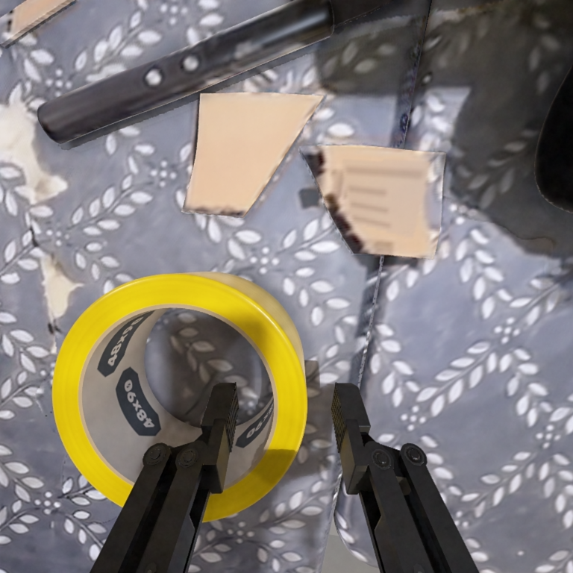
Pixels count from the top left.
measured depth of the black handle located at column 107, row 103:
131 millimeters
Distance (the yellow tape roll located at column 107, row 354, the black handle located at column 107, row 103):
124 millimeters
the plain brown cardboard scrap located at column 254, row 127 depth from viewpoint:
137 millimeters
pixel column 227, row 427 depth from viewpoint:
88 millimeters
greater camera distance (pixel column 565, row 90, pixel column 122, row 533):
pixel column 565, row 90
camera range to the yellow tape roll located at column 107, row 354:
118 millimeters
